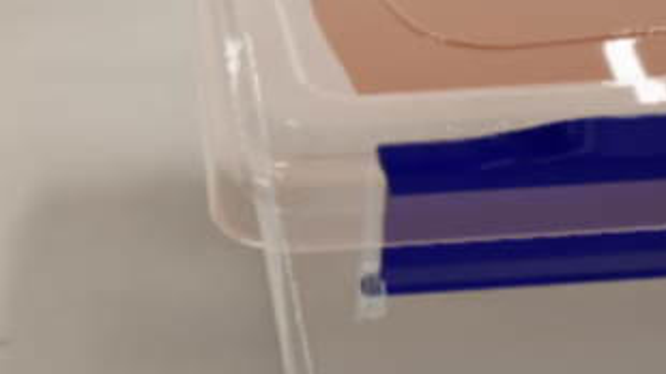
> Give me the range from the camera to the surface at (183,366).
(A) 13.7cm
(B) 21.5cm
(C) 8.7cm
(B)
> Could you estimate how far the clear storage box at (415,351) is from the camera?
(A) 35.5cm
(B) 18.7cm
(B)
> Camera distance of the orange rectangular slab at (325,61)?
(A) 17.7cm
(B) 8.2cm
(A)
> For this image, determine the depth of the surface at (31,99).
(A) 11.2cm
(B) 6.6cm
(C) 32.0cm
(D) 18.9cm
(C)
